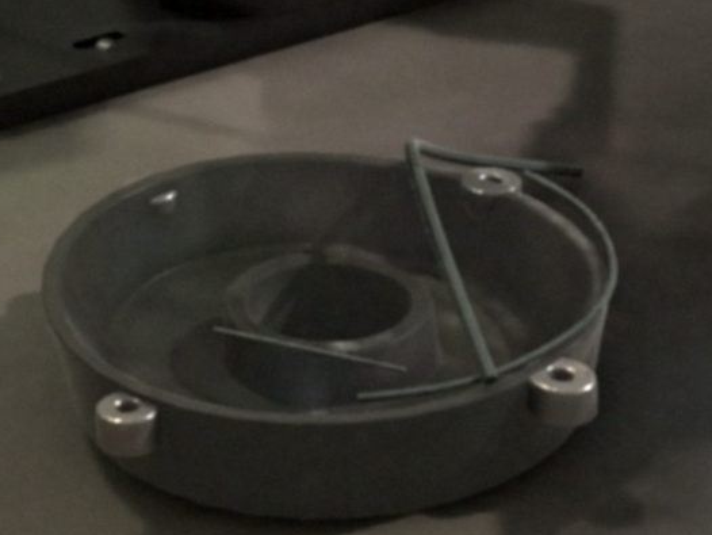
In this image, the depth of pixel 351,164 is roughly 106 cm.
In this image, the depth of pixel 267,57 is roughly 117 cm.
In this image, the depth of pixel 214,469 is roughly 97 cm.
In this image, the depth of pixel 50,496 is roughly 98 cm.
In this image, the depth of pixel 501,329 is roughly 103 cm.
